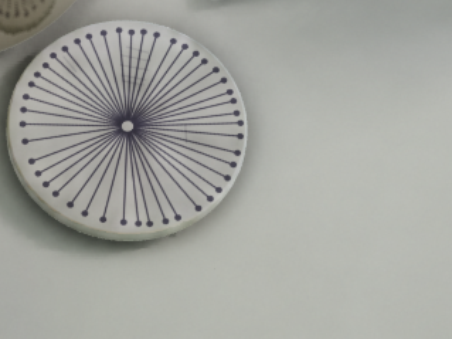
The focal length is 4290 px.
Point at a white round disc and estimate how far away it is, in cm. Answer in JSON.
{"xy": [112, 114], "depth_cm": 183.4}
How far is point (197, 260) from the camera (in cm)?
181.3
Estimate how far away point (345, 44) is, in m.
1.866
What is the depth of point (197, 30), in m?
1.866
